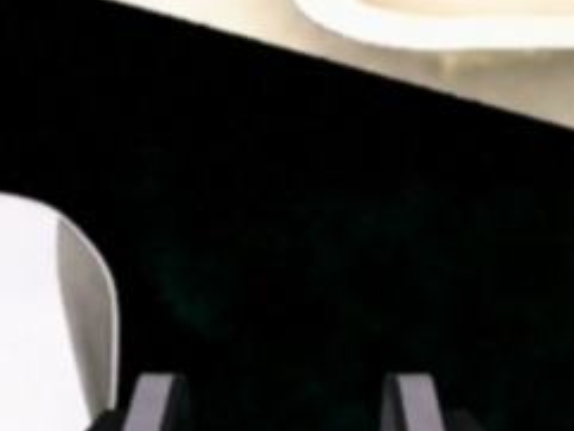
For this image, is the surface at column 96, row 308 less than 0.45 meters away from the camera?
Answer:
Yes.
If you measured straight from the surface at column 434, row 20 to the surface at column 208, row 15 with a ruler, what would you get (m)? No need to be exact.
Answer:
roughly 0.07 meters
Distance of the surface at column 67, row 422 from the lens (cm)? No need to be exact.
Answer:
Close to 18 centimeters.
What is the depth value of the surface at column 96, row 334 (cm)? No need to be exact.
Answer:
Roughly 19 centimeters.
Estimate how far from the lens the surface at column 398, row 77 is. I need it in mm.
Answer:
207 millimeters from the camera.
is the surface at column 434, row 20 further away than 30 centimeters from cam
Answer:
No.
